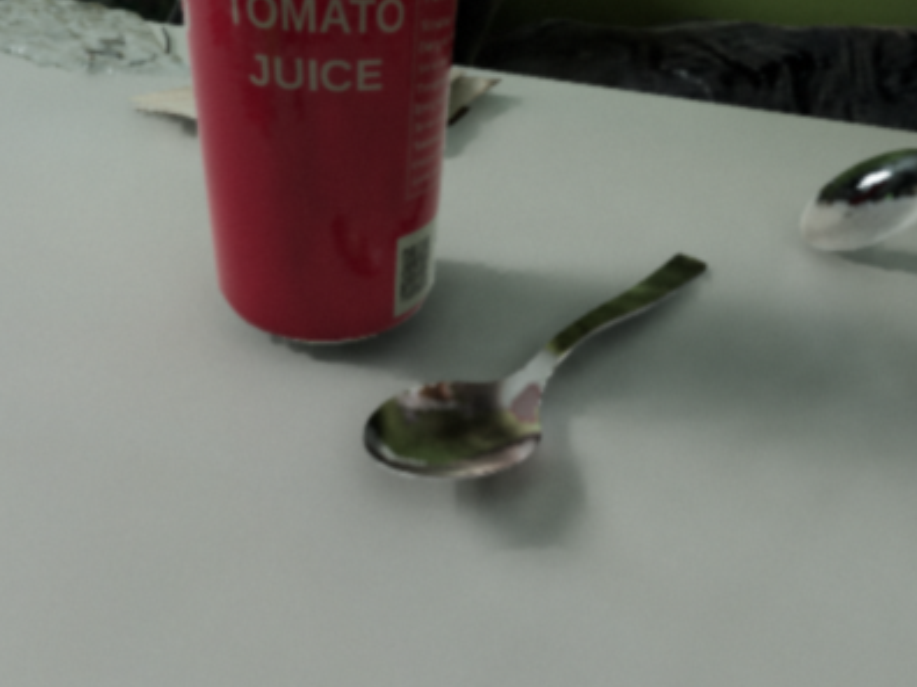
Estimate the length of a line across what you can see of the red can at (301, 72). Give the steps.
Actual span ≈ 6.1 cm
Edges: (190, 63), (450, 85)
Span in pixels = sqrt((450 - 190)^2 + (85 - 63)^2) = 261 px
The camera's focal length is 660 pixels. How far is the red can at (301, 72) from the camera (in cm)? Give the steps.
Depth = focal length * actual span / span in pixels = 660 * 6.1 / 261 = 15.4 cm
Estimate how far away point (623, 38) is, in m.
0.79
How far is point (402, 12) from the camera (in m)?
0.14
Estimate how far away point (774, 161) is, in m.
0.34
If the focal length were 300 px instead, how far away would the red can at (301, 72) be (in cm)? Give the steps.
Depth = focal length * actual span / span in pixels = 300 * 6.1 / 261 = 7.0 cm
